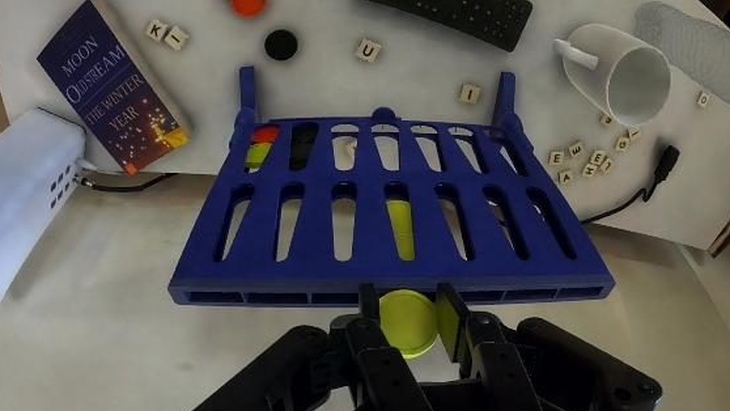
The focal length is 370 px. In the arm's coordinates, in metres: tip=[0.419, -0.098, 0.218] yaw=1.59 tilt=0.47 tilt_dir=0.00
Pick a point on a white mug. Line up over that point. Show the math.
White mug: at (607, 60)
Going straight down, the gripper lands at: (377, 117)
Gap right in the picture ≈ 0.188 m
Gap up in the picture ≈ 0.091 m
Picture right, in the arm's axes = (cos(yaw), sin(yaw)) = (cos(1.59), sin(1.59)) = (-0.019, 1.000)
Picture up, in the arm's axes = (-sin(yaw), cos(yaw)) = (-1.000, -0.019)
Move = gap right * picture right + gap up * picture up = 0.188 * (-0.019, 1.000) + 0.091 * (-1.000, -0.019) = (-0.095, 0.186) m
Goal = tip + move = (0.419, -0.098) + (-0.095, 0.186) = (0.324, 0.088) m
Length of the move = sqrt((-0.095)^2 + 0.186^2) = 0.209 m
Lined up to begin with (within 0.02 m)? 0.209 >= 0.02, so no
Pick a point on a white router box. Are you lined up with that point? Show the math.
White router box: at (34, 186)
Going straight down, the gripper lands at: (377, 117)
Gap right in the picture ≈ -0.346 m
Gap up in the picture ≈ -0.006 m
Picture right, in the arm's axes = (cos(yaw), sin(yaw)) = (cos(1.59), sin(1.59)) = (-0.019, 1.000)
Picture up, in the arm's axes = (-sin(yaw), cos(yaw)) = (-1.000, -0.019)
Move = gap right * picture right + gap up * picture up = -0.346 * (-0.019, 1.000) + (-0.006) * (-1.000, -0.019) = (0.013, -0.346) m
Goal = tip + move = (0.419, -0.098) + (0.013, -0.346) = (0.432, -0.444) m
Length of the move = sqrt(0.013^2 + (-0.346)^2) = 0.346 m
Lined up (within 0.02 m)? 0.346 >= 0.02, so no
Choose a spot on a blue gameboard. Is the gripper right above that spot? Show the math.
Blue gameboard: at (544, 263)
Going straight down, the gripper lands at: (377, 117)
Gap right in the picture ≈ 0.087 m
Gap up in the picture ≈ -0.003 m
Picture right, in the arm's axes = (cos(yaw), sin(yaw)) = (cos(1.59), sin(1.59)) = (-0.019, 1.000)
Picture up, in the arm's axes = (-sin(yaw), cos(yaw)) = (-1.000, -0.019)
Move = gap right * picture right + gap up * picture up = 0.087 * (-0.019, 1.000) + (-0.003) * (-1.000, -0.019) = (0.001, 0.087) m
Goal = tip + move = (0.419, -0.098) + (0.001, 0.087) = (0.420, -0.011) m
Length of the move = sqrt(0.001^2 + 0.087^2) = 0.087 m
Lined up (within 0.02 m)? 0.087 >= 0.02, so no
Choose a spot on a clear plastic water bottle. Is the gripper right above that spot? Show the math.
Clear plastic water bottle: at (675, 29)
Going straight down, the gripper lands at: (377, 117)
Gap right in the picture ≈ 0.278 m
Gap up in the picture ≈ 0.143 m
Picture right, in the arm's axes = (cos(yaw), sin(yaw)) = (cos(1.59), sin(1.59)) = (-0.019, 1.000)
Picture up, in the arm's axes = (-sin(yaw), cos(yaw)) = (-1.000, -0.019)
Move = gap right * picture right + gap up * picture up = 0.278 * (-0.019, 1.000) + 0.143 * (-1.000, -0.019) = (-0.148, 0.275) m
Goal = tip + move = (0.419, -0.098) + (-0.148, 0.275) = (0.271, 0.177) m
Length of the move = sqrt((-0.148)^2 + 0.275^2) = 0.312 m
Lined up (within 0.02 m)? 0.312 >= 0.02, so no
